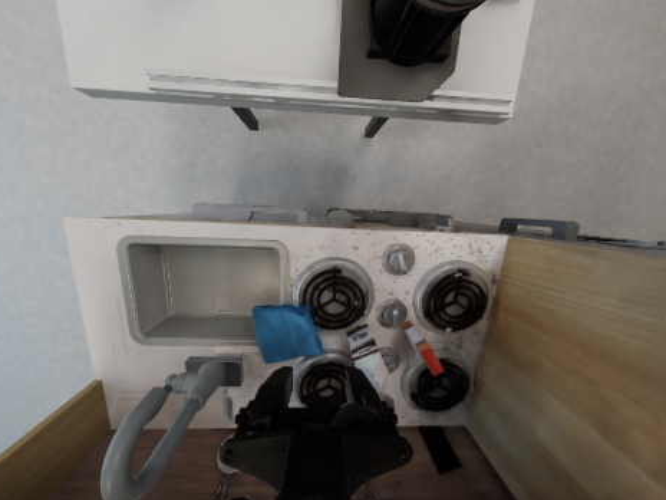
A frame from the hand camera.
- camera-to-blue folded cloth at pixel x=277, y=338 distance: 13.9 inches
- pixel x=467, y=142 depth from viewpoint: 36.3 inches
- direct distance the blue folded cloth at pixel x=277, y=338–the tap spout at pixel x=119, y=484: 8.1 inches
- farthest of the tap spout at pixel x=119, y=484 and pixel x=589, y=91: Pixel x=589, y=91
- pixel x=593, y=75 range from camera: 35.9 inches
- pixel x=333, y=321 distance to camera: 13.7 inches
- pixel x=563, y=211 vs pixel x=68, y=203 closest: Pixel x=68, y=203
